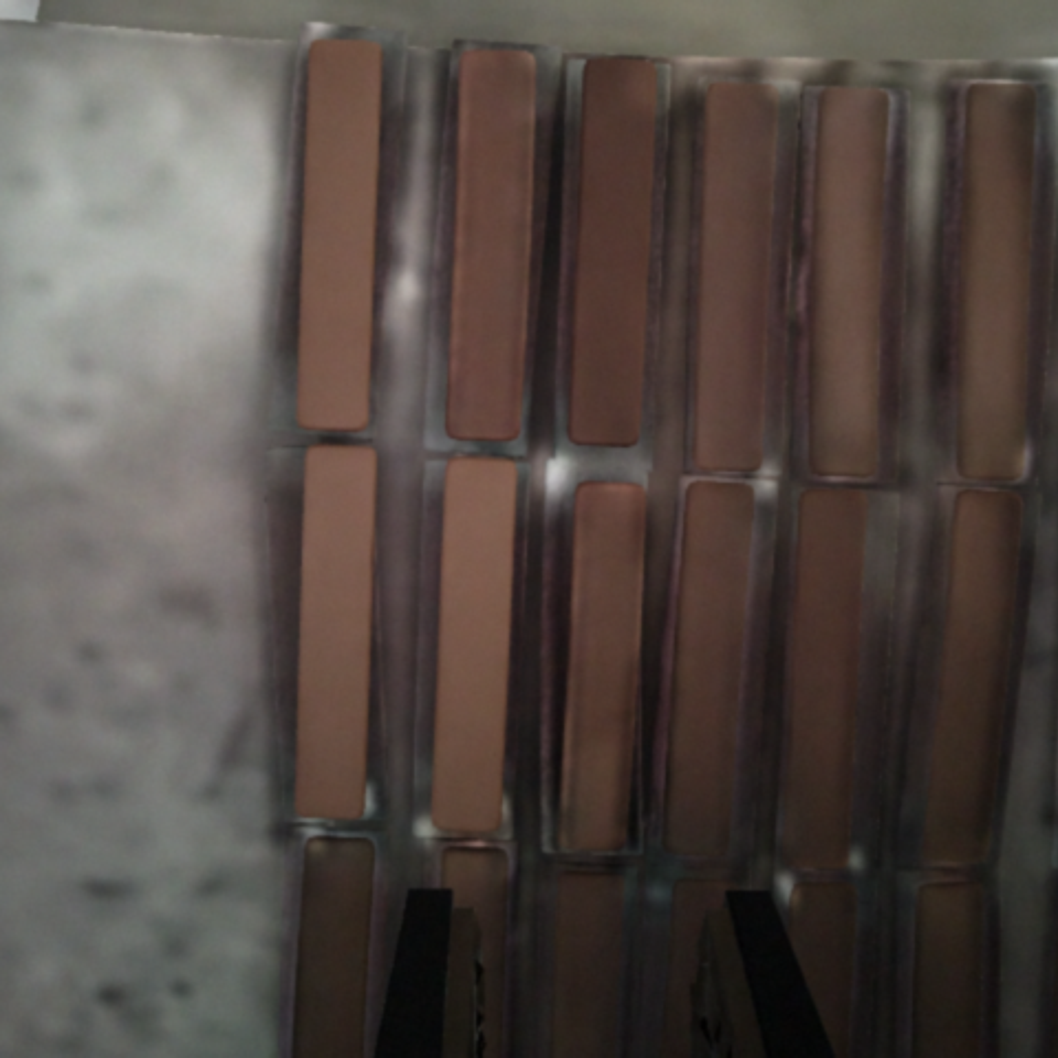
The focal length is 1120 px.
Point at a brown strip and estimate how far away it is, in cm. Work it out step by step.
Pixel: (503, 314)
Opposite edges: (483, 440), (499, 50)
Apparent span = √((499 − 483)² + (440 − 50)²) = 390 px
Actual span ≈ 6.5 cm
Depth = focal length × actual span ÷ apparent span = 1120 × 6.5 ÷ 390 = 18.7 cm
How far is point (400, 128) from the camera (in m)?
0.19
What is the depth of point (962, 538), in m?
0.19
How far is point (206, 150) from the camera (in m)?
0.19
